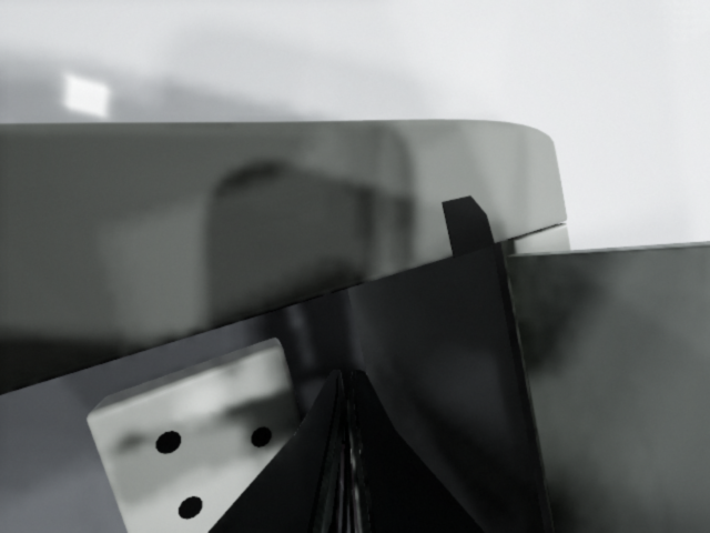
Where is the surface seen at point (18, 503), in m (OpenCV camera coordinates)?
(-0.088, 0.062, 0.074)

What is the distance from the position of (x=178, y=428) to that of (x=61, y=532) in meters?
0.043

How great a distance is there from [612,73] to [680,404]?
5.9 centimetres

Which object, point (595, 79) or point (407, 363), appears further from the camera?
point (407, 363)

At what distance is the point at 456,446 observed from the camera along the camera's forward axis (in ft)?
0.214

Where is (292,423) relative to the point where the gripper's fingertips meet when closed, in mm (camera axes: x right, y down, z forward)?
(-17, 9, -6)

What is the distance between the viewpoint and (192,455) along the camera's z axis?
7.8cm

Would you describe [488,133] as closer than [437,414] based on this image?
Yes

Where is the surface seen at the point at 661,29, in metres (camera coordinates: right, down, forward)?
(0.065, -0.051, 0.060)

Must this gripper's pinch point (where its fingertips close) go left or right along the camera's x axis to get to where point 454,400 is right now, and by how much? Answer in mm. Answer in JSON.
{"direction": "right", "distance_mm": 25}

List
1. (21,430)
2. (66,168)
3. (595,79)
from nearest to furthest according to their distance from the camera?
(66,168) → (595,79) → (21,430)

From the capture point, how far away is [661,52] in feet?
0.197

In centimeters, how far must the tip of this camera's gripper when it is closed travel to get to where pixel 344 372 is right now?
1.3

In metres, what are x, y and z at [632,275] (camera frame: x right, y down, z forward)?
(0.027, 0.001, 0.028)

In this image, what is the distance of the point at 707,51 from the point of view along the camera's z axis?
0.068 metres

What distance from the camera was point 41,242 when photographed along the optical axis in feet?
0.068

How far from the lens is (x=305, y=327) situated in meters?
0.102

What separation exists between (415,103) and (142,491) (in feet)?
0.358

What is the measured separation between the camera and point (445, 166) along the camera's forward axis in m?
0.035

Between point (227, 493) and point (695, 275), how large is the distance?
0.358ft

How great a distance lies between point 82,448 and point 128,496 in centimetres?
2.0

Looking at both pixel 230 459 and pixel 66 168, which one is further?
pixel 230 459

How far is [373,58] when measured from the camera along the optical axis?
1.35 inches

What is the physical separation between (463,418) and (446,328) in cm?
2.0

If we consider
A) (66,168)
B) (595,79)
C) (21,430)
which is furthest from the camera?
(21,430)

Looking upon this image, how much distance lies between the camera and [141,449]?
0.074 meters
